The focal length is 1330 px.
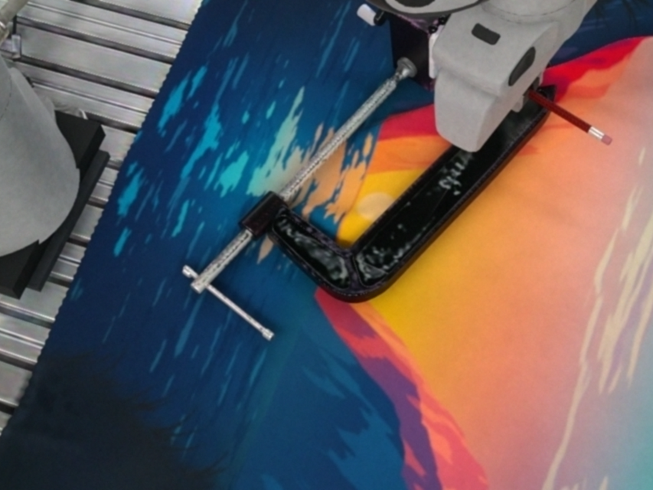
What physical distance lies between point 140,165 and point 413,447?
1.182 ft

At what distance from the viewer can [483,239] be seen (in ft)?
3.693

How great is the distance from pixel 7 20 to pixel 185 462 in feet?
1.477

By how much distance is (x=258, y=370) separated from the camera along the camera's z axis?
1.090 metres

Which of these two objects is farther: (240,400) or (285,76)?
(285,76)

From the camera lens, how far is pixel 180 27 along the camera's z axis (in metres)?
1.277

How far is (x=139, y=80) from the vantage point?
1.238 m

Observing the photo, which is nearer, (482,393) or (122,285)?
(482,393)

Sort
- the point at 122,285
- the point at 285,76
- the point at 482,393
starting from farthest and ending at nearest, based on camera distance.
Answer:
the point at 285,76
the point at 122,285
the point at 482,393

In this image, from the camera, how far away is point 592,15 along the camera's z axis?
1221 mm

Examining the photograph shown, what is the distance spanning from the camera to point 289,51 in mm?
1236

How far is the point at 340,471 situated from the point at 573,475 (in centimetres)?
18.0

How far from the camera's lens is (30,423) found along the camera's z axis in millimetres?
1087

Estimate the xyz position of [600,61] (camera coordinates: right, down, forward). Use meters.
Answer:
(0.240, -0.161, 1.165)

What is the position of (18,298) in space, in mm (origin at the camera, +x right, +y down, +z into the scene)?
(-257, 45, 1111)

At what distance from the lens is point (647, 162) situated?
3.755ft

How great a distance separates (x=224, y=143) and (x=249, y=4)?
6.10 inches

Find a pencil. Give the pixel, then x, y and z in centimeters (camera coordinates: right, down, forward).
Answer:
[538,97], at (17.8, -12.4, 111.5)
